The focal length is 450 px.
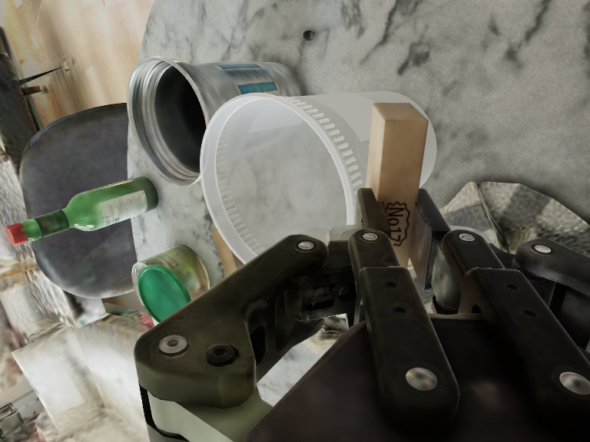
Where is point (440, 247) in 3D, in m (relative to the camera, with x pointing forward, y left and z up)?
(0.132, -0.043, -0.008)

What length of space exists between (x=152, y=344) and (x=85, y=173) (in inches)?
33.51

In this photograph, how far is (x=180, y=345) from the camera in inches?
3.35

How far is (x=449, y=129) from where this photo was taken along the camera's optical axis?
1.043ft

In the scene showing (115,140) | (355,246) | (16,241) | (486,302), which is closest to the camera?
(486,302)

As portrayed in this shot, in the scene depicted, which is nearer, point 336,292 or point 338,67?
point 336,292

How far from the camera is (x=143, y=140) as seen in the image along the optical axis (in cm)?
36.5

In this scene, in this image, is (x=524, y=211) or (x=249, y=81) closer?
(x=524, y=211)

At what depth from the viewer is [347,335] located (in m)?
0.095

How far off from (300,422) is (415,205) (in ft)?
0.319

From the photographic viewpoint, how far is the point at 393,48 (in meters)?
0.325

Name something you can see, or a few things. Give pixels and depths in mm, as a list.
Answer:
- wooden block (399, 193): 153 mm
- green bottle (134, 199): 578 mm

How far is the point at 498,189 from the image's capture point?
30.1 cm

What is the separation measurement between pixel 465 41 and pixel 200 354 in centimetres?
28.3

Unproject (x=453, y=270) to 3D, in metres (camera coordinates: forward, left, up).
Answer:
(0.116, -0.041, -0.013)

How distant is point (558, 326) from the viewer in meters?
0.085

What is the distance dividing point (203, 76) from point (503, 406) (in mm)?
286

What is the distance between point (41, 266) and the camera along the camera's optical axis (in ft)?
2.876
